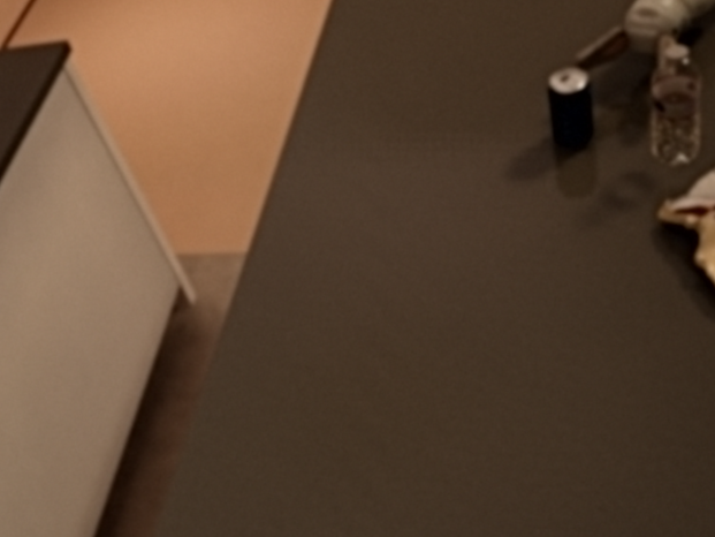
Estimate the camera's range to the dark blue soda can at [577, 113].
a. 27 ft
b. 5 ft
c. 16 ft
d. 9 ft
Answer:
b. 5 ft
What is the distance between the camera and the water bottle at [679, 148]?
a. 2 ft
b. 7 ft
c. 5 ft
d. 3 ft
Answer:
c. 5 ft
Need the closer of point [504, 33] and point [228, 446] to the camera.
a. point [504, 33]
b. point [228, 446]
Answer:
b. point [228, 446]
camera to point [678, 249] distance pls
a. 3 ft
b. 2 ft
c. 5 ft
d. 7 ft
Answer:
c. 5 ft
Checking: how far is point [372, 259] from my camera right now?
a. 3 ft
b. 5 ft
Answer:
b. 5 ft
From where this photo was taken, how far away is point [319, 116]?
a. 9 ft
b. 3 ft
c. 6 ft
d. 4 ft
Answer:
c. 6 ft
